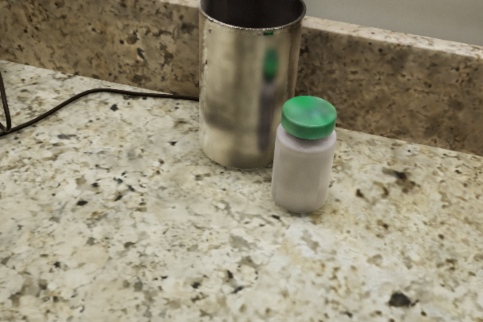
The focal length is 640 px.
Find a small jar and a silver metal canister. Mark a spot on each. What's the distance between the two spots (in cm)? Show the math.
Small jar: pixel (295, 166), depth ~ 49.7 cm
Silver metal canister: pixel (240, 80), depth ~ 50.9 cm
Offset across the image ~ 8.0 cm
Depth offset = 50.9 - 49.7 = 1.2 cm
Straight-line distance = sqrt(offset across the image**2 + depth offset**2) = sqrt(8.0**2 + 1.2**2) = 8.1 cm
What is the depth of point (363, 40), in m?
0.569
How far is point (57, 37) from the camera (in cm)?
65.0
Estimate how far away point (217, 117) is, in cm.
54.0
